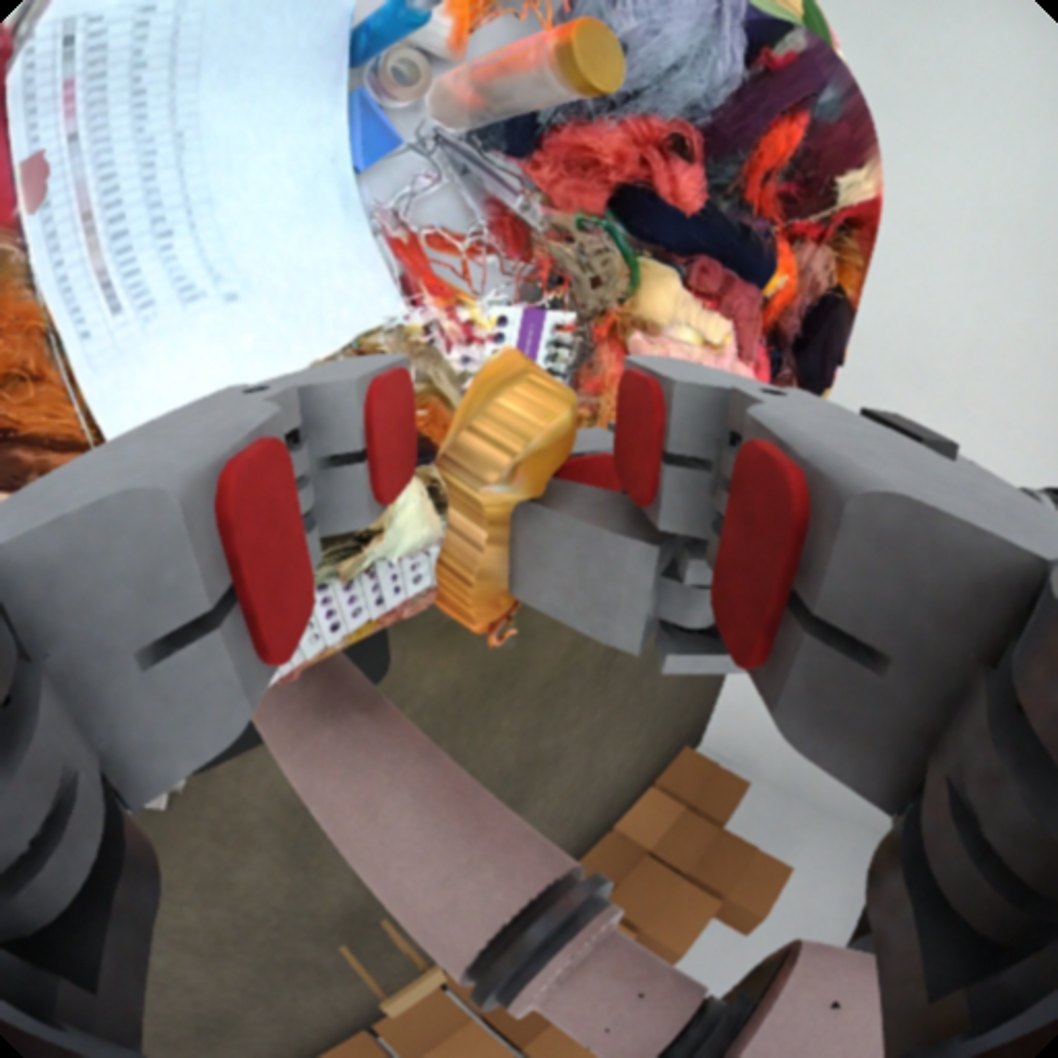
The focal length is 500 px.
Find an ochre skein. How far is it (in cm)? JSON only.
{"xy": [480, 449], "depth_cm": 11.6}
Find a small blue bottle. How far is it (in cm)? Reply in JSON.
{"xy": [368, 34], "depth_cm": 19.5}
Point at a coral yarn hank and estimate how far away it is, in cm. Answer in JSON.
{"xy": [558, 176], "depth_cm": 38.0}
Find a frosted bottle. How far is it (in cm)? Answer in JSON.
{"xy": [451, 102], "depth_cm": 27.0}
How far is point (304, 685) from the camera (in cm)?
50.0
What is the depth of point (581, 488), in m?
0.146
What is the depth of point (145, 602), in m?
0.042
